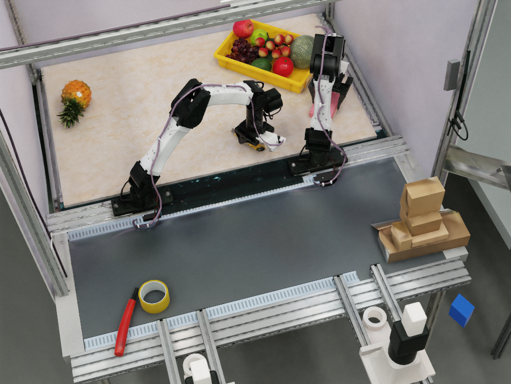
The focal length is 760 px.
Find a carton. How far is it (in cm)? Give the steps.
Pixel: (430, 196)
Edge pixels: (399, 203), (445, 191)
Apparent size = sqrt((445 - 399)^2 + (203 - 191)^2) = 48 px
True size: about 14.8 cm
Depth = focal length * true size / apparent size = 760 * 14.8 / 48 = 234.3 cm
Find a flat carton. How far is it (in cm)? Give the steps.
Pixel: (431, 238)
Edge pixels: (412, 247), (446, 228)
Apparent size = sqrt((446 - 412)^2 + (247 - 228)^2) = 39 px
True size: about 11.9 cm
Depth = focal length * true size / apparent size = 760 * 11.9 / 39 = 231.9 cm
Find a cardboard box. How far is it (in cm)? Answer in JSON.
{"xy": [457, 232], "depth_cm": 235.9}
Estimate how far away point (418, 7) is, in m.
2.327
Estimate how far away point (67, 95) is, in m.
2.726
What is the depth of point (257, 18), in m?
3.088
